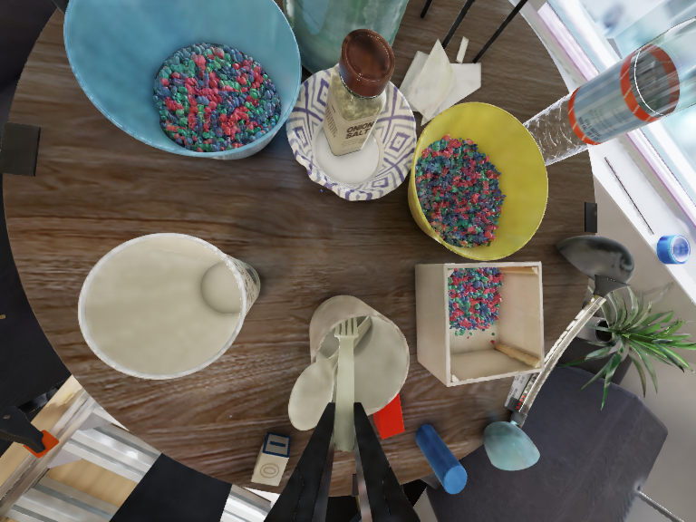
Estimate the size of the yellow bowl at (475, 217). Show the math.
Real span ≈ 17.5 cm
Edges: (468, 258), (490, 104)
Apparent span = sqrt((490 - 468)^2 + (258 - 104)^2) = 156 px
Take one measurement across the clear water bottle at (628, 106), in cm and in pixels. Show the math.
Real span ≈ 6.1 cm
Edges: (607, 68), (640, 127)
Apparent span = sqrt((640 - 607)^2 + (127 - 68)^2) = 68 px
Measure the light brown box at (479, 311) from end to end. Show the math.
Real span ≈ 13.2 cm
Edges: (478, 262), (481, 381)
Apparent span = sqrt((481 - 478)^2 + (381 - 262)^2) = 119 px
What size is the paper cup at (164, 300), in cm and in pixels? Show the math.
Real span ≈ 8.8 cm
Edges: (126, 374), (197, 238)
Apparent span = sqrt((197 - 126)^2 + (374 - 238)^2) = 153 px
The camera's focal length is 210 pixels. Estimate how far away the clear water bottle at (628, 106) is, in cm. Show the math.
Depth = focal length * real span / apparent span = 210 * 6.1 / 68 = 18.8 cm
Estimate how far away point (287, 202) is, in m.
0.251
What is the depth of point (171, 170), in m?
0.227
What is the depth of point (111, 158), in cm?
21.6
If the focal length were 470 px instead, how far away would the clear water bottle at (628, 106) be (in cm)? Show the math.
Depth = focal length * real span / apparent span = 470 * 6.1 / 68 = 42.2 cm
